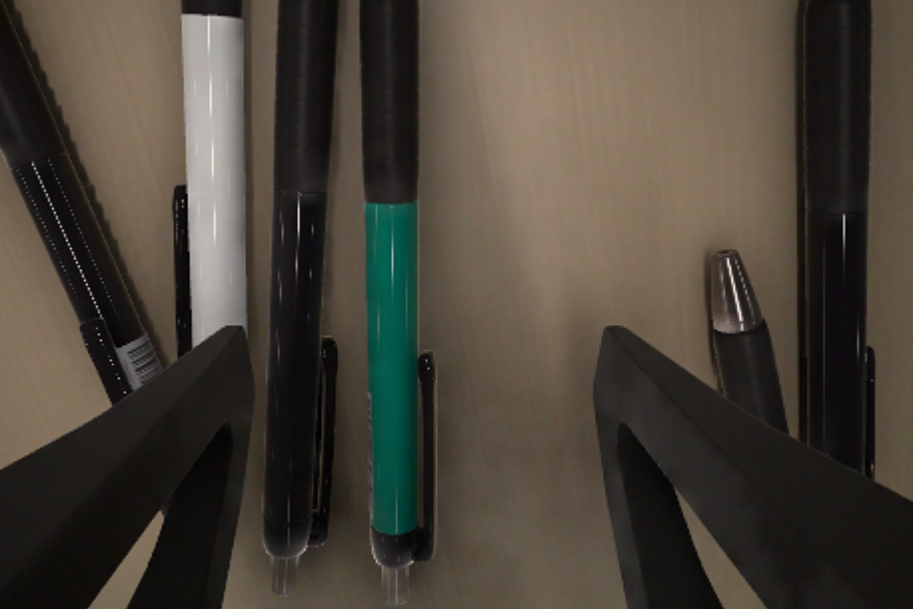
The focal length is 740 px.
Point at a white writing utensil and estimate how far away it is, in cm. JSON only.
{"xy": [204, 288], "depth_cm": 14.2}
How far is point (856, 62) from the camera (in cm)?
13.0
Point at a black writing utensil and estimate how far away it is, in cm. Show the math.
Location: (20, 112)
Opposite edges: (12, 177), (65, 153)
Size in pixels = √((65 - 12)² + (177 - 153)²) = 58 px
True size ≈ 1.0 cm
Distance = focal length × true size / size in pixels = 740 × 1.0 / 58 = 12.8 cm
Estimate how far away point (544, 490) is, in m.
0.167
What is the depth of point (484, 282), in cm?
15.3
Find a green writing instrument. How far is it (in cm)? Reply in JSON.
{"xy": [396, 458], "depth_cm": 15.2}
